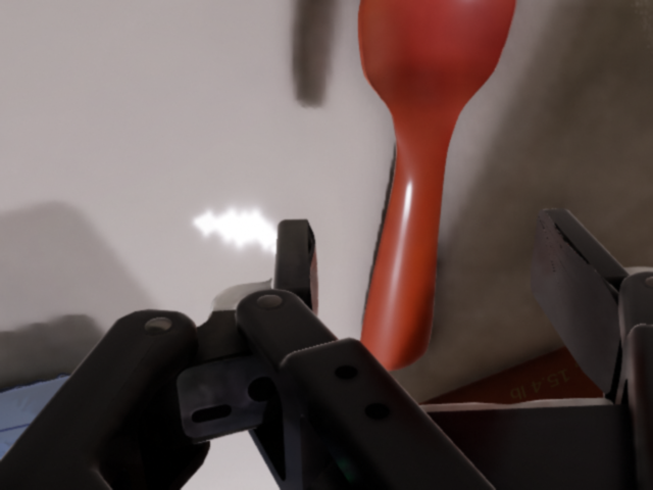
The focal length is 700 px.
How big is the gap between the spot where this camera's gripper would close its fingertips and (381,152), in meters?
0.028

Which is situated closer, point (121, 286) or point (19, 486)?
point (19, 486)

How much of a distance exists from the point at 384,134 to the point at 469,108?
0.072 feet

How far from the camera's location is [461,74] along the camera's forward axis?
0.162 meters

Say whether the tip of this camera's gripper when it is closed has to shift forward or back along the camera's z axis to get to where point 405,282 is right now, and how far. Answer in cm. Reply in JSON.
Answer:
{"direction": "forward", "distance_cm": 3.4}

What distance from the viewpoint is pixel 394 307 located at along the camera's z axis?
0.696 ft

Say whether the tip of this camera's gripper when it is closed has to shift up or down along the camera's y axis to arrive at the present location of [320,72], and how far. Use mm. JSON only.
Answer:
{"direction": "up", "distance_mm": 41}

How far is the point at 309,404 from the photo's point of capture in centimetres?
9.1

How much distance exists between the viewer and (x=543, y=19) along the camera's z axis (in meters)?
0.158

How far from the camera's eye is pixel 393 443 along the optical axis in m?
0.080

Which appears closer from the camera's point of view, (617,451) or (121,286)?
(617,451)

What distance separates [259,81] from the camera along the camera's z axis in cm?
16.6

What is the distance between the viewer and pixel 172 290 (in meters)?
0.216

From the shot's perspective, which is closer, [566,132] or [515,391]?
[566,132]

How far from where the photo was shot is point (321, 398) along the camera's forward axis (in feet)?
0.291

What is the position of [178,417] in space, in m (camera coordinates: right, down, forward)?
(-0.024, 0.028, 0.115)

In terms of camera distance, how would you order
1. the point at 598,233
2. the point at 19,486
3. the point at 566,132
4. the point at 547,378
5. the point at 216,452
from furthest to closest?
the point at 216,452, the point at 547,378, the point at 598,233, the point at 566,132, the point at 19,486

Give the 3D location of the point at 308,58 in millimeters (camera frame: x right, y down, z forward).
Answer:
(-4, -43, 162)

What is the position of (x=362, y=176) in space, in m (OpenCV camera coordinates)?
(0.010, -0.018, 0.187)

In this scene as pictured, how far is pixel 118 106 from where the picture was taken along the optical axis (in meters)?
0.169

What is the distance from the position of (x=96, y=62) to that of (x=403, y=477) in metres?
0.124

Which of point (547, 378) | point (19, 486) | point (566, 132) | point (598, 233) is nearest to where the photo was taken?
point (19, 486)

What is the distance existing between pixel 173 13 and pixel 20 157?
0.058 m

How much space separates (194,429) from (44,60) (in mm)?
95

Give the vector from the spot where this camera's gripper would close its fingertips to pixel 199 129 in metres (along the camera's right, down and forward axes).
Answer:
(-0.054, -0.029, 0.004)

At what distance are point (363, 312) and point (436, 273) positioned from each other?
0.031 meters

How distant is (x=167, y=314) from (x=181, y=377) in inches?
0.44
